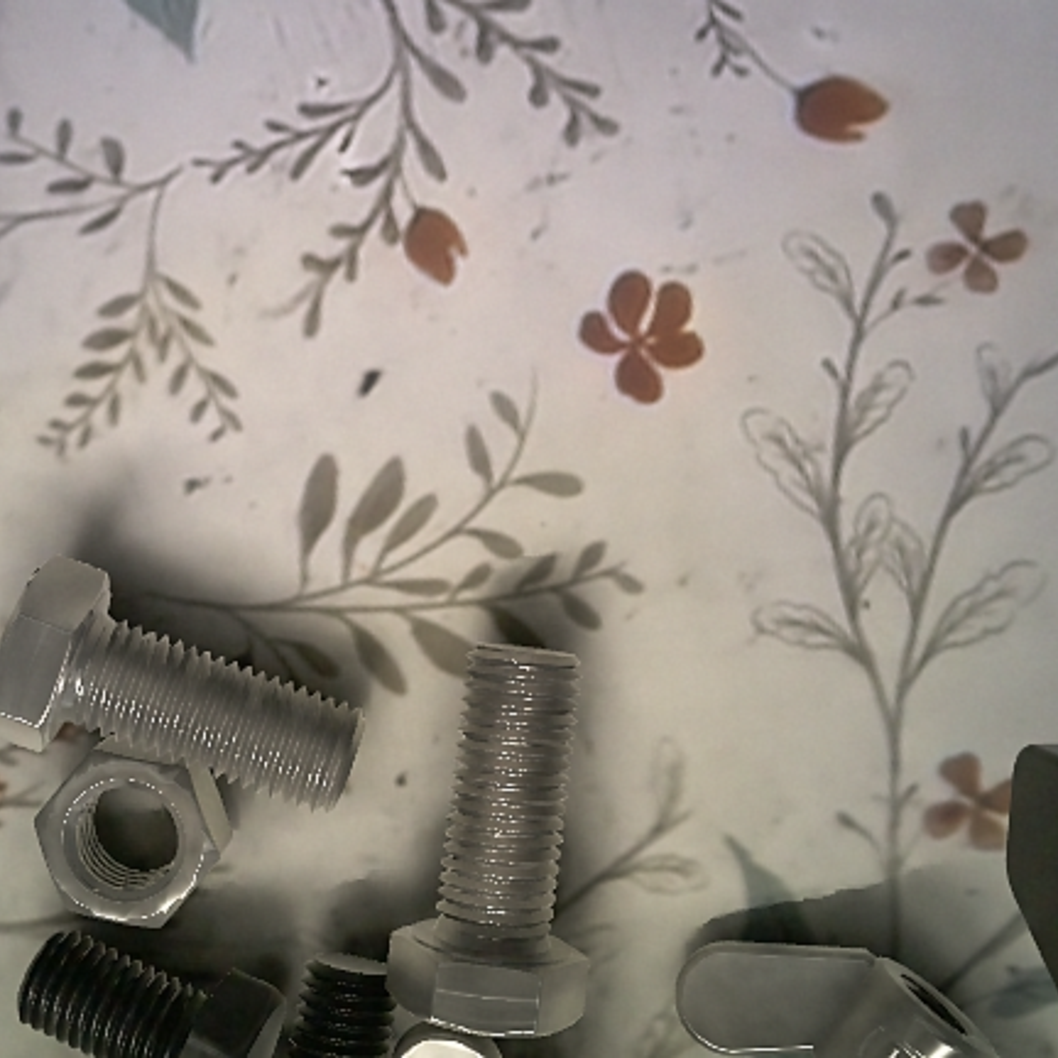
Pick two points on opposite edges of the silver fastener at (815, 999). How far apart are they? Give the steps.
True span ~ 3.8 cm
Endpoints: (673, 996), (952, 1003)
Apparent span = sqrt((952 - 673)**2 + (1003 - 996)**2) = 279 px
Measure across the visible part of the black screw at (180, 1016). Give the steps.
True span ~ 3.6 cm
Endpoints: (23, 979), (276, 1039)
Apparent span = sqrt((276 - 23)**2 + (1039 - 979)**2) = 260 px
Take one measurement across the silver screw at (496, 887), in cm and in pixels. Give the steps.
True span ~ 4.9 cm
Endpoints: (480, 1035), (523, 646)
Apparent span = sqrt((523 - 480)**2 + (1035 - 646)**2) = 391 px
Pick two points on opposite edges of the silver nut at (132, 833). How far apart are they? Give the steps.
True span ~ 2.3 cm
Endpoints: (68, 778), (195, 888)
Apparent span = sqrt((195 - 68)**2 + (888 - 778)**2) = 168 px
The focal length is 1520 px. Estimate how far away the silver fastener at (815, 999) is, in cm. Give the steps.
Distance = focal length * true span / apparent span = 1520 * 3.8 / 279 = 20.7 cm
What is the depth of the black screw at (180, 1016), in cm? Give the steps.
Distance = focal length * true span / apparent span = 1520 * 3.6 / 260 = 21.0 cm
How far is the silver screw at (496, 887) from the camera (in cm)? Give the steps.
Distance = focal length * true span / apparent span = 1520 * 4.9 / 391 = 19.0 cm
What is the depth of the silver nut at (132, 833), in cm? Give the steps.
Distance = focal length * true span / apparent span = 1520 * 2.3 / 168 = 20.8 cm
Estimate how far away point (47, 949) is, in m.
0.210
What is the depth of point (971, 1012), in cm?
21.3
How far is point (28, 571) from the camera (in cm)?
21.8
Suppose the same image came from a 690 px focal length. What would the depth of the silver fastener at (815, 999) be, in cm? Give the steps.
Distance = focal length * true span / apparent span = 690 * 3.8 / 279 = 9.4 cm
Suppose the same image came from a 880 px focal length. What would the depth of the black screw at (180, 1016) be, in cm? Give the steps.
Distance = focal length * true span / apparent span = 880 * 3.6 / 260 = 12.2 cm
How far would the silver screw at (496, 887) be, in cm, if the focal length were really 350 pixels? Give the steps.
Distance = focal length * true span / apparent span = 350 * 4.9 / 391 = 4.4 cm
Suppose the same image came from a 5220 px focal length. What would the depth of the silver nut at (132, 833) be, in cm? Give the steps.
Distance = focal length * true span / apparent span = 5220 * 2.3 / 168 = 71.5 cm
